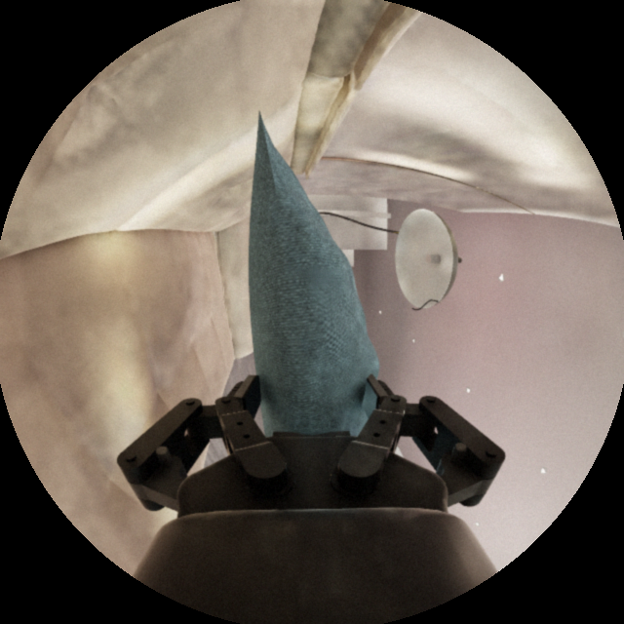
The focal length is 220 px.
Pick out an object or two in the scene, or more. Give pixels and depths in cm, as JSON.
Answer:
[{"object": "off-white disc", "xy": [419, 238], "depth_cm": 85.5}, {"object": "blue cushion", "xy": [303, 312], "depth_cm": 9.6}]

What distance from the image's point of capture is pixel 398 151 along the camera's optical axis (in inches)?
32.54

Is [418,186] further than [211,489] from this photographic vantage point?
Yes

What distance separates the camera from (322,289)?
10.1 centimetres

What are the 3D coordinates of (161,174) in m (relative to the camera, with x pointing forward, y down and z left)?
(0.168, -0.151, 0.165)

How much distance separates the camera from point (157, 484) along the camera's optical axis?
4.5cm

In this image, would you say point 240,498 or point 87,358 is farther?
point 87,358

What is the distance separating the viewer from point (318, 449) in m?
0.068

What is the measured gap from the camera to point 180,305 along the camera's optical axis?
0.433 m

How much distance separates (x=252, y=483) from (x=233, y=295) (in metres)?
0.885

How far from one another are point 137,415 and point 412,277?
41.42 inches

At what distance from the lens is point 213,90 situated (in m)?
0.097

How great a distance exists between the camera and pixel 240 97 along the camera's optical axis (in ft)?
0.424

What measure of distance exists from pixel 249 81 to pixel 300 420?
260mm

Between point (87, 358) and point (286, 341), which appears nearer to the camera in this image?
point (286, 341)

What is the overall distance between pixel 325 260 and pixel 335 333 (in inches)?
1.36

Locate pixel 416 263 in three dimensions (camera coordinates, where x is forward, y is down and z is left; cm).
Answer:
(91.1, -22.0, -47.7)

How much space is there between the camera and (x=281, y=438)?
7.4 centimetres
